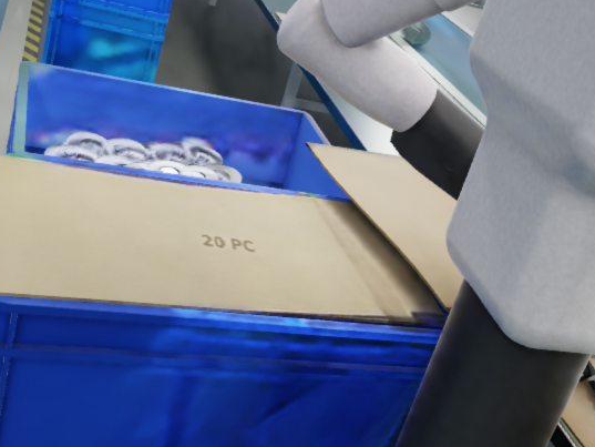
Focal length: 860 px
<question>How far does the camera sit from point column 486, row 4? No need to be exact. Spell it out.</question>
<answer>seventy-three centimetres</answer>
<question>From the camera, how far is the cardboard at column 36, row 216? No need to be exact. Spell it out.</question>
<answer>one hundred fifteen centimetres</answer>
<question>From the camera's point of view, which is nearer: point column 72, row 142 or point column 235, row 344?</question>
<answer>point column 235, row 344</answer>
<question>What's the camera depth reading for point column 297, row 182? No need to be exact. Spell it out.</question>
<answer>one hundred eighty-seven centimetres</answer>
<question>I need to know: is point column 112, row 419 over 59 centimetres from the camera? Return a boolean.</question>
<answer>true</answer>
